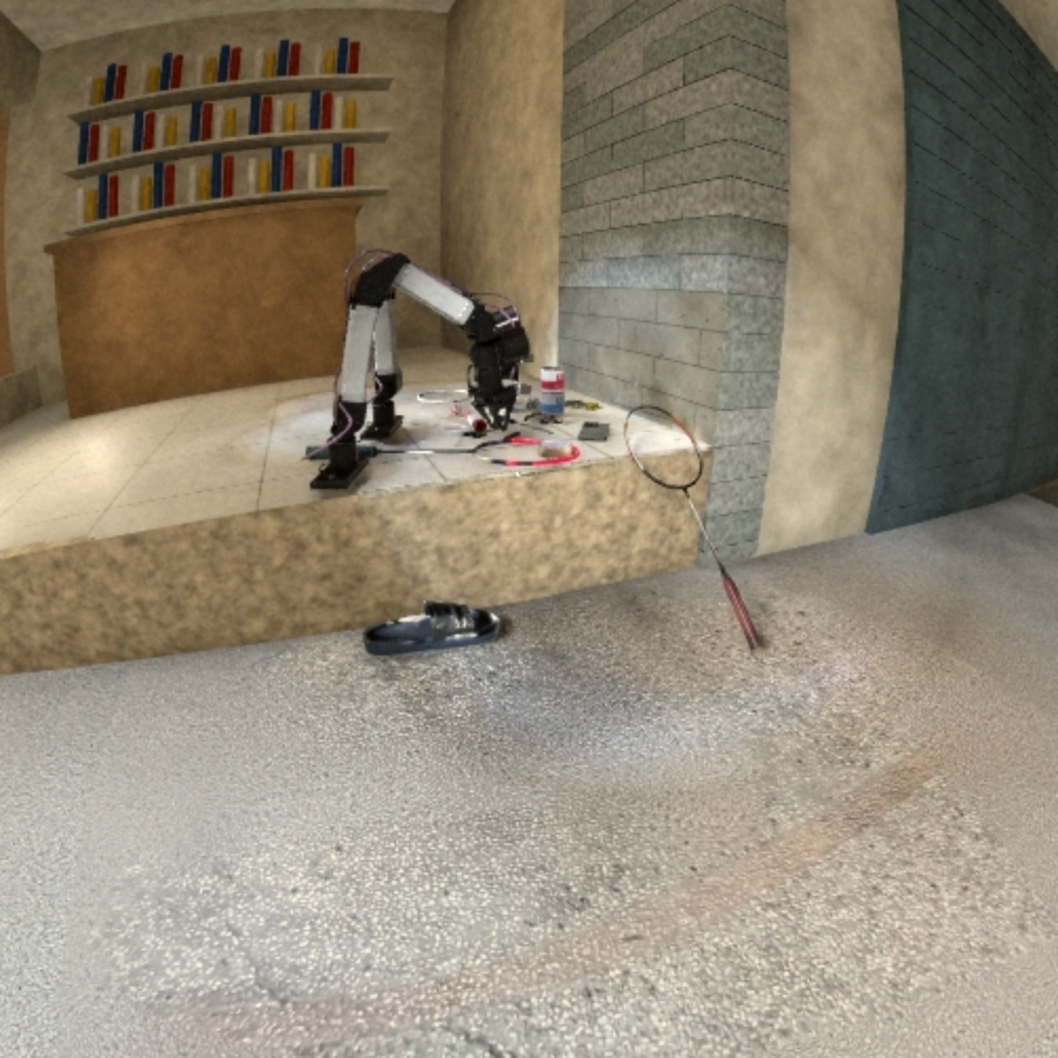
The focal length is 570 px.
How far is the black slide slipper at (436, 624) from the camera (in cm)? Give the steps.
Physical size: about 30.1 cm
Edge pixels: (362, 633), (499, 617)
Size in pixels = sqrt((499 - 362)^2 + (633 - 617)^2) = 138 px
Distance = focal length * physical size / size in pixels = 570 * 30.1 / 138 = 124.3 cm
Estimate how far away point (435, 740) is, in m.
0.911
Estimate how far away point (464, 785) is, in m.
0.822
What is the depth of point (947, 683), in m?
1.062
